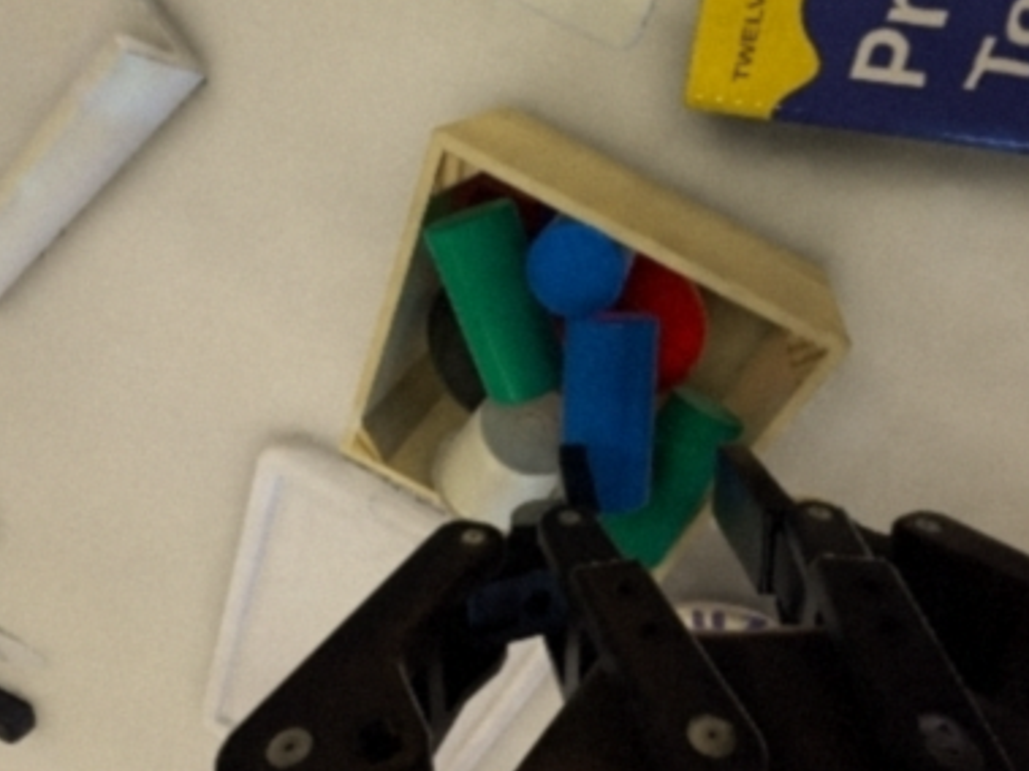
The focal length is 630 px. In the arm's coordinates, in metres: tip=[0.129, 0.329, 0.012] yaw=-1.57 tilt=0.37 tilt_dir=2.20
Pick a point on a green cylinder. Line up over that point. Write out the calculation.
Green cylinder: at (479, 289)
Where the gripper would land: (668, 379)
Gap right in the picture ≈ -0.057 m
Gap up in the picture ≈ 0.036 m
Picture right, in the arm's axes = (cos(yaw), sin(yaw)) = (cos(-1.57), sin(-1.57)) = (0.001, -1.000)
Picture up, in the arm's axes = (-sin(yaw), cos(yaw)) = (1.000, 0.001)
Move = gap right × picture right + gap up × picture up = -0.057 × (0.001, -1.000) + 0.036 × (1.000, 0.001) = (0.036, 0.057) m
Target = tip + move = (0.129, 0.329) + (0.036, 0.057) = (0.165, 0.386) m
Length of the move = √(0.036² + 0.057²) = 0.067 m
Lined up before moving (within 0.02 m)? 0.067 ≥ 0.02, so no
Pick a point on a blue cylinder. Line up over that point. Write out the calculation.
Blue cylinder: at (617, 362)
Where the gripper would land: (668, 379)
Gap right in the picture ≈ -0.014 m
Gap up in the picture ≈ 0.019 m
Picture right, in the arm's axes = (cos(yaw), sin(yaw)) = (cos(-1.57), sin(-1.57)) = (0.001, -1.000)
Picture up, in the arm's axes = (-sin(yaw), cos(yaw)) = (1.000, 0.001)
Move = gap right × picture right + gap up × picture up = -0.014 × (0.001, -1.000) + 0.019 × (1.000, 0.001) = (0.019, 0.014) m
Target = tip + move = (0.129, 0.329) + (0.019, 0.014) = (0.148, 0.343) m
Length of the move = √(0.019² + 0.014²) = 0.024 m
Lined up before moving (within 0.02 m)? 0.024 ≥ 0.02, so no
